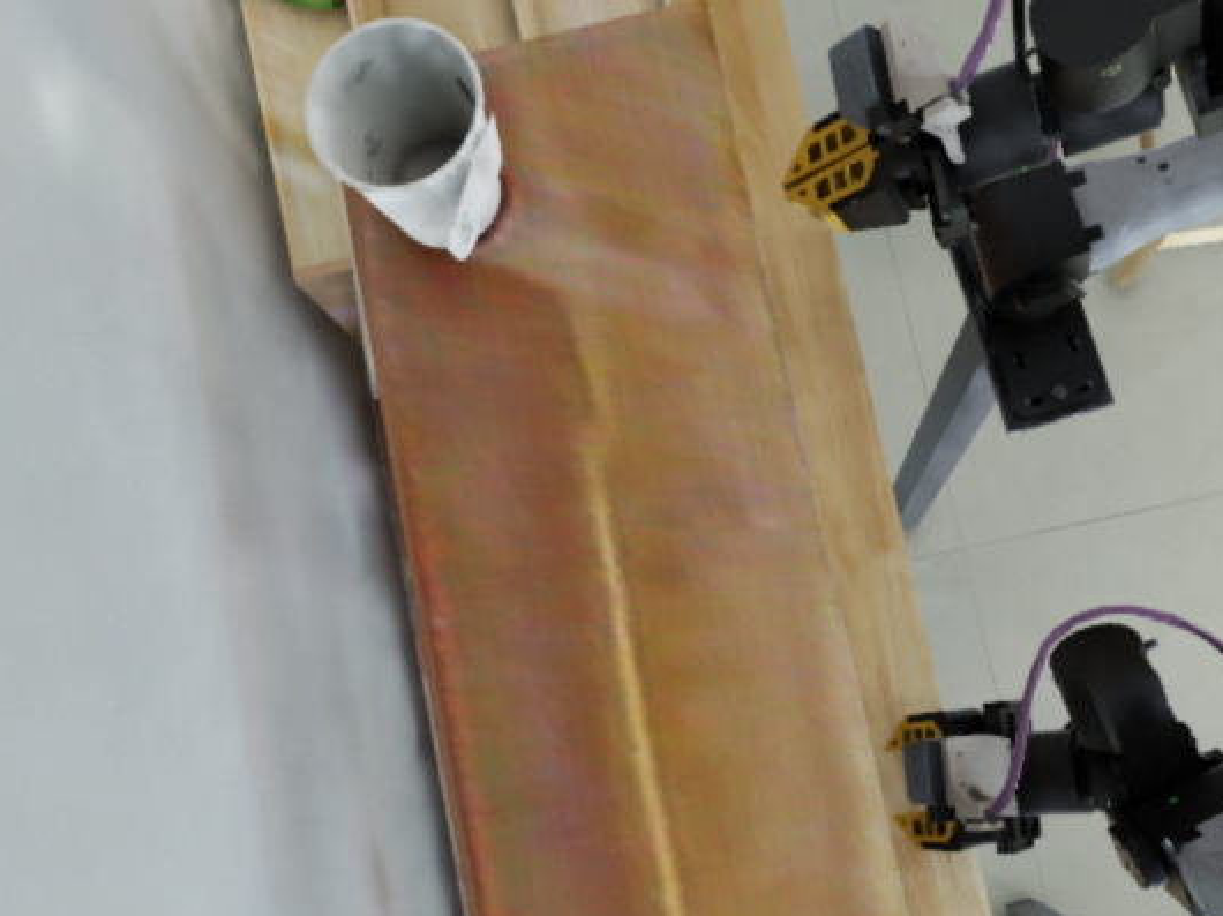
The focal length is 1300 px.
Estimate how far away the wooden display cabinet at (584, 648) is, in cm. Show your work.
Actual span ~ 19.9 cm
Opposite edges: (422, 684), (837, 593)
Apparent span = sqrt((837 - 422)**2 + (684 - 593)**2) = 425 px
Depth = focal length * actual span / apparent span = 1300 * 19.9 / 425 = 60.9 cm
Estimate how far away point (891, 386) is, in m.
2.029
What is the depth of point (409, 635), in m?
1.038
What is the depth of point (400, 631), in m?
1.014
